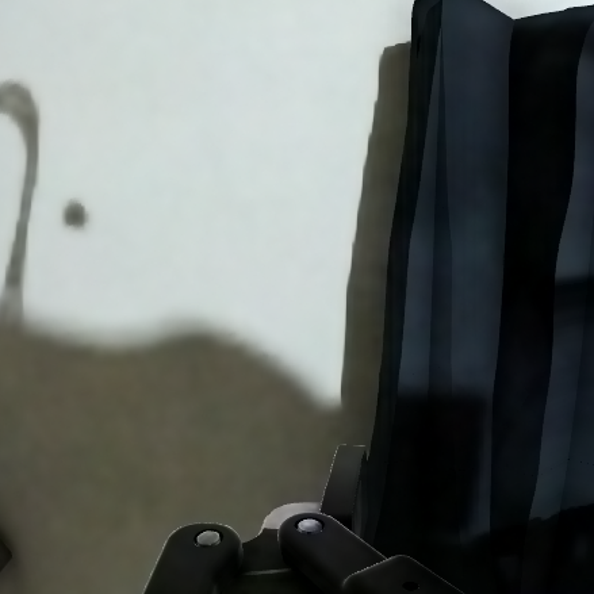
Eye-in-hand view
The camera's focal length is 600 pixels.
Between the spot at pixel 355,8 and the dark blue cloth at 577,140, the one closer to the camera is the dark blue cloth at 577,140.
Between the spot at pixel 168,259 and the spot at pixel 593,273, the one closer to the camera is the spot at pixel 593,273.
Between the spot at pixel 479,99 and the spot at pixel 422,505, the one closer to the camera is the spot at pixel 479,99.
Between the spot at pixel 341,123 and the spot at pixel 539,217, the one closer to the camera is the spot at pixel 539,217.
